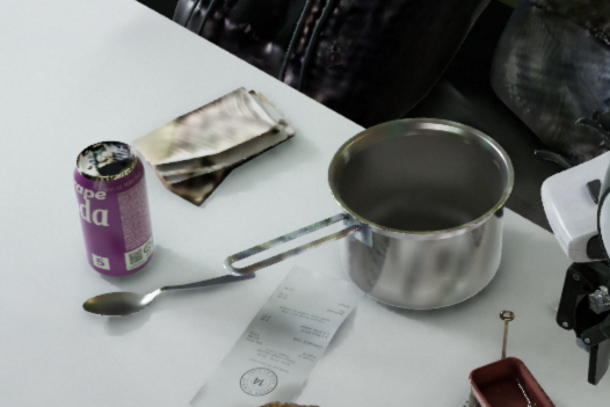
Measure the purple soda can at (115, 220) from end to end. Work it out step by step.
Actual size ≈ 13.0 cm
Edge pixels: (104, 141), (123, 275)
Size in the image = √((123 - 104)² + (275 - 141)²) = 135 px
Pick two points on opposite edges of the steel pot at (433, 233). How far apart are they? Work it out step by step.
Actual size ≈ 16.3 cm
Edge pixels: (356, 286), (388, 122)
Size in the image = √((388 - 356)² + (286 - 122)²) = 167 px
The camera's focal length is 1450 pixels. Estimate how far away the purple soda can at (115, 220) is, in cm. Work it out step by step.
Distance = focal length × actual size / size in the image = 1450 × 13.0 / 135 = 139.6 cm
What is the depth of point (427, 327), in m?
1.326
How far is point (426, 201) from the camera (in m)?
1.458
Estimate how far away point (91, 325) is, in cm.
132.9
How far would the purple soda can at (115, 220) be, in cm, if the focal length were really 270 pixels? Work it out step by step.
Distance = focal length × actual size / size in the image = 270 × 13.0 / 135 = 26.0 cm
